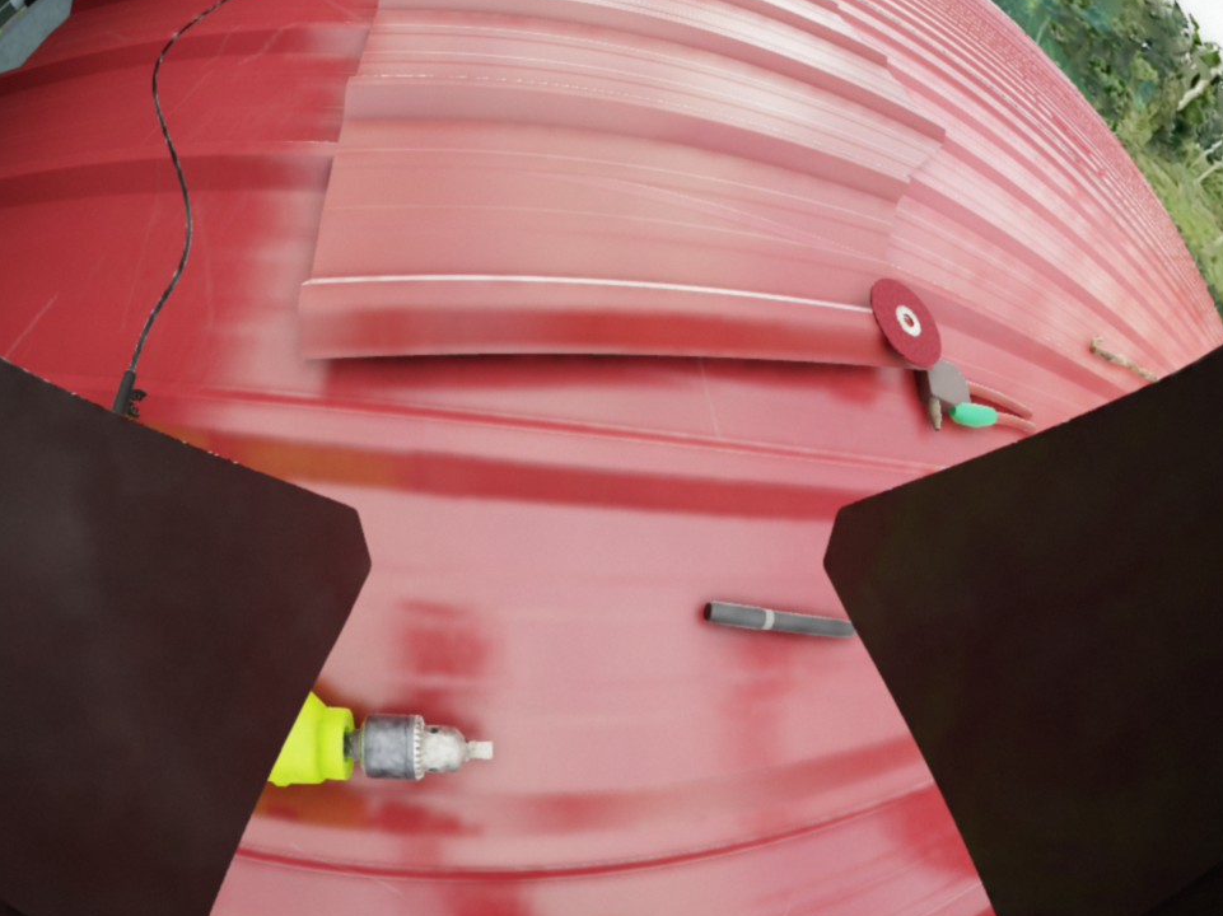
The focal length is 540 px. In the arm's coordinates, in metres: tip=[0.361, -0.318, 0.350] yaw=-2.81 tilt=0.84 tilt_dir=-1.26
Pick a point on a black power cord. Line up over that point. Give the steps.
Black power cord: at (124, 398)
Spot straight below the gripper: (582, 621)
Gap right in the image ≈ -0.311 m
Gap up in the image ≈ 0.111 m
Image right, in the arm's axes = (cos(yaw), sin(yaw)) = (cos(-2.81), sin(-2.81)) = (-0.946, -0.326)
Image up, in the arm's axes = (-sin(yaw), cos(yaw)) = (0.326, -0.946)
Move = gap right × image right + gap up × image up = -0.311 × (-0.946, -0.326) + 0.111 × (0.326, -0.946) = (0.330, -0.004) m
New position = tip + move = (0.361, -0.318) + (0.330, -0.004) = (0.691, -0.322) m
Length of the move = √(0.330² + (-0.004)²) = 0.330 m
Lined up already (within 0.02 m)? 0.330 ≥ 0.02, so no
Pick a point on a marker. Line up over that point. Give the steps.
Marker: at (798, 626)
Spot straight below the gripper: (582, 621)
Gap right in the image ≈ 0.164 m
Gap up in the image ≈ -0.009 m
Image right, in the arm's axes = (cos(yaw), sin(yaw)) = (cos(-2.81), sin(-2.81)) = (-0.946, -0.326)
Image up, in the arm's axes = (-sin(yaw), cos(yaw)) = (0.326, -0.946)
Move = gap right × image right + gap up × image up = 0.164 × (-0.946, -0.326) + (-0.009) × (0.326, -0.946) = (-0.158, -0.045) m
New position = tip + move = (0.361, -0.318) + (-0.158, -0.045) = (0.203, -0.363) m
Length of the move = √((-0.158)² + (-0.045)²) = 0.164 m
Lined up already (within 0.02 m)? 0.164 ≥ 0.02, so no
